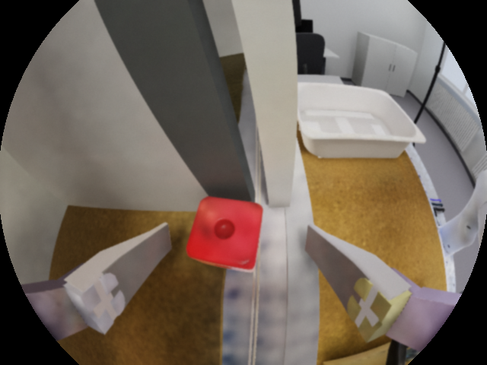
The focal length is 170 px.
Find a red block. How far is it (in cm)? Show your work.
Position in the image: (213, 226)
Endpoints: (191, 227), (260, 238)
Span in the image = √((260 - 191)² + (238 - 227)²) = 70 px
Physical span ≈ 3.5 cm
Depth = focal length × physical span / span in the image = 170 × 3.5 / 70 = 8.5 cm
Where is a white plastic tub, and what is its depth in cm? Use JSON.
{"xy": [326, 130], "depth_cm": 47.6}
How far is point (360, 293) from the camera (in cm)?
3.6
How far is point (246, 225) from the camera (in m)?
0.08
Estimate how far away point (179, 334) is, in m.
0.08
